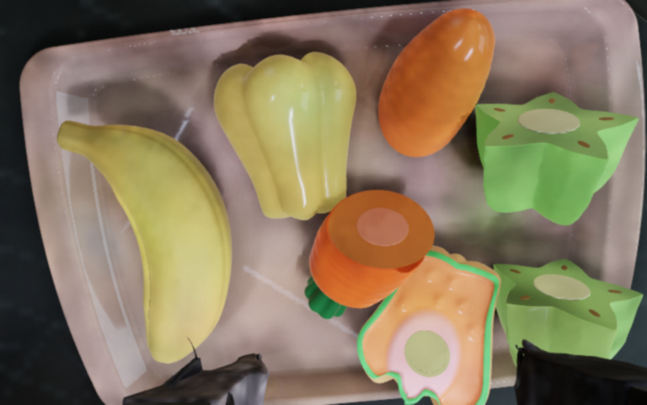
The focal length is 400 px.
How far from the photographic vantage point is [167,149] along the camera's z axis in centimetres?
12.9

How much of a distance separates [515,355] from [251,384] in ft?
0.370

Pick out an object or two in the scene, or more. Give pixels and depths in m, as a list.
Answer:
- light green toy fruit (553, 153): 0.117 m
- yellow banana (186, 222): 0.130 m
- orange toy food (382, 240): 0.133 m
- yellow toy pepper (286, 142): 0.129 m

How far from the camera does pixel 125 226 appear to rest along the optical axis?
6.34 inches

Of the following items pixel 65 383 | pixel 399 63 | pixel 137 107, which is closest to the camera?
pixel 399 63

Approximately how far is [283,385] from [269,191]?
0.282 feet

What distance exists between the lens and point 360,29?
13.9 centimetres

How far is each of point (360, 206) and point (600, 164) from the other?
0.235 feet

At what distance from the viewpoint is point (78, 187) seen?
15.2 centimetres

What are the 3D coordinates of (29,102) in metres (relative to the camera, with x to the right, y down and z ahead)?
(-0.103, -0.035, 0.141)

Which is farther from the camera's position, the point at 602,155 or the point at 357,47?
the point at 357,47

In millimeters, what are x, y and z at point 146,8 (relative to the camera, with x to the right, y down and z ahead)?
(-65, -71, 146)

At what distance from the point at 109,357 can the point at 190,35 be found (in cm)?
12.9

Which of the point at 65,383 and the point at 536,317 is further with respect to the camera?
the point at 65,383

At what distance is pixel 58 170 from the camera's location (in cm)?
14.6

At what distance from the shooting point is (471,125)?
153mm

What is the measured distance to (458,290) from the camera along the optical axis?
14.8 centimetres

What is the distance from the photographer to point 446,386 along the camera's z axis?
0.144m
